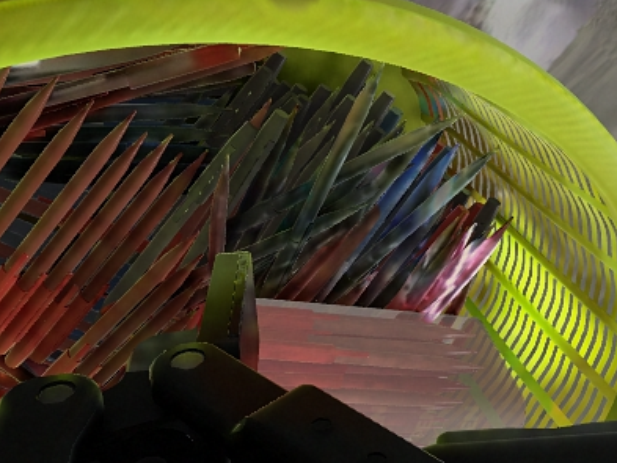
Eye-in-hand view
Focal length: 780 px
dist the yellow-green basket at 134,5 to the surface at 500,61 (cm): 10.1
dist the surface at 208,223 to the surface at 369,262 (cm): 8.1
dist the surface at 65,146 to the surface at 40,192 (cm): 6.8
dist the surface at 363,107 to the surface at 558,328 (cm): 16.0
